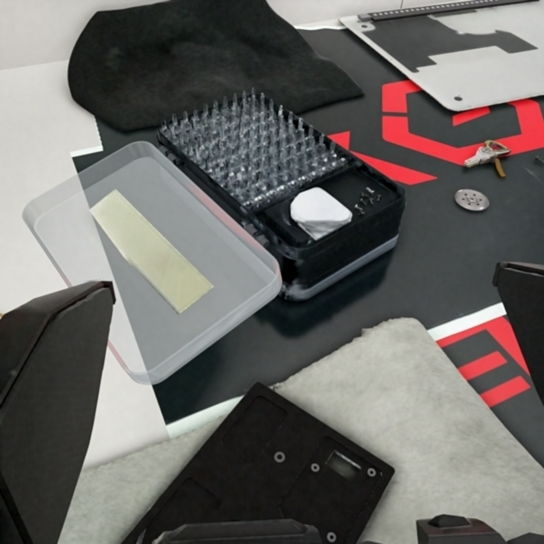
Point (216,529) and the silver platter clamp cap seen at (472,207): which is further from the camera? silver platter clamp cap seen at (472,207)
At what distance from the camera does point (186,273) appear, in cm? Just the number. 27.9
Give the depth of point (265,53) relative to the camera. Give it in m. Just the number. 0.477
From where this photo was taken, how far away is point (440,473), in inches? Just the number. 8.1
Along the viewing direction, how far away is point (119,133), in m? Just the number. 0.398
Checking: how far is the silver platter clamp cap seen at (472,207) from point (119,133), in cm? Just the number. 27.1
